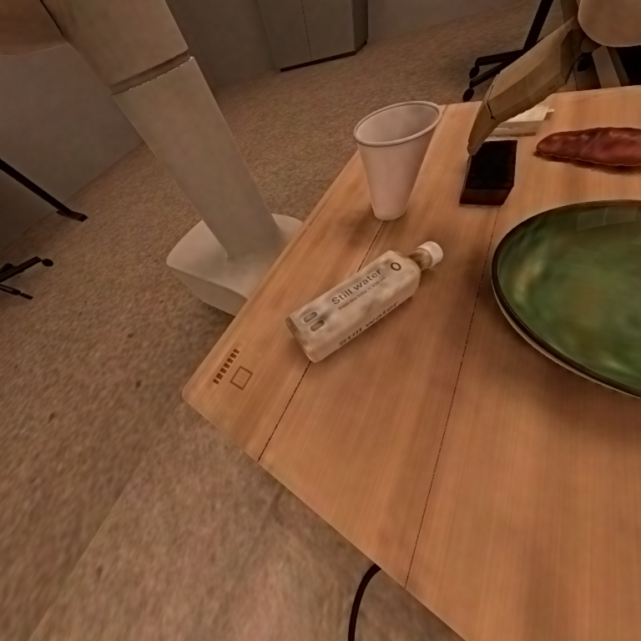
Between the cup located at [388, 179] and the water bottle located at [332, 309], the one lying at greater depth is the cup.
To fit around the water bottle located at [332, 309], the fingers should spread 6 centimeters.
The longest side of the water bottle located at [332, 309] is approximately 19 centimeters.
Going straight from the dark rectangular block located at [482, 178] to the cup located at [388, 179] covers 15 centimeters.
